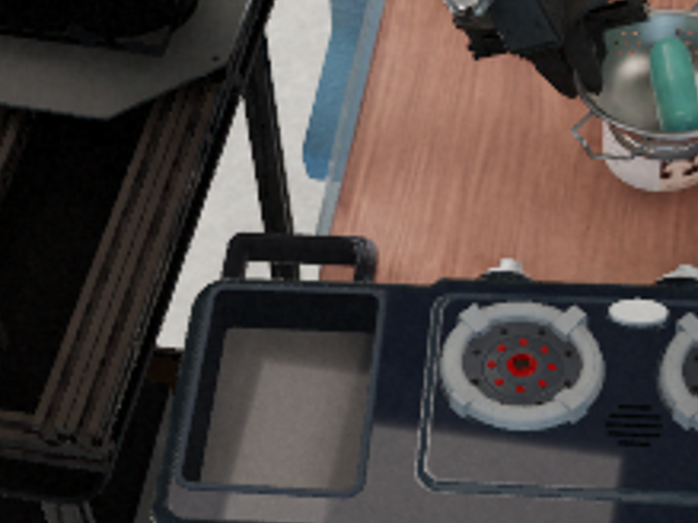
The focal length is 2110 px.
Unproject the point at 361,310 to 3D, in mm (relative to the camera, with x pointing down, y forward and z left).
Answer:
(27, 1137, -7)

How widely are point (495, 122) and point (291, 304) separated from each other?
0.652 feet

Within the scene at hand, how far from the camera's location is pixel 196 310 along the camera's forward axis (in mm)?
1131

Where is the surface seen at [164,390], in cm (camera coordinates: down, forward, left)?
(9.0, 147.0, 12.9)

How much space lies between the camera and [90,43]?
52.91 inches

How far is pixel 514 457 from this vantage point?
1.051 metres

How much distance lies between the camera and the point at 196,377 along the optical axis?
43.23 inches

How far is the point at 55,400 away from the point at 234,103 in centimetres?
28.1

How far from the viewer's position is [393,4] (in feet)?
4.376

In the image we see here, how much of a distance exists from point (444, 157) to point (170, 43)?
8.36 inches

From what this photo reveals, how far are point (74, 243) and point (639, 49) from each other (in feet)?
1.226

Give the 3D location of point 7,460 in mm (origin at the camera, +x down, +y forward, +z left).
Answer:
(116, 1211, 197)

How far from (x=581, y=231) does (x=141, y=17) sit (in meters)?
0.320

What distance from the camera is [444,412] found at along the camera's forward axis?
1071 mm

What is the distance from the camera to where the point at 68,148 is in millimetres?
1371

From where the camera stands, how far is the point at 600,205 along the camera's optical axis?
1.212 metres

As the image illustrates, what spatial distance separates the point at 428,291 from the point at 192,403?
14.1 cm

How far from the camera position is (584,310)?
3.633 ft
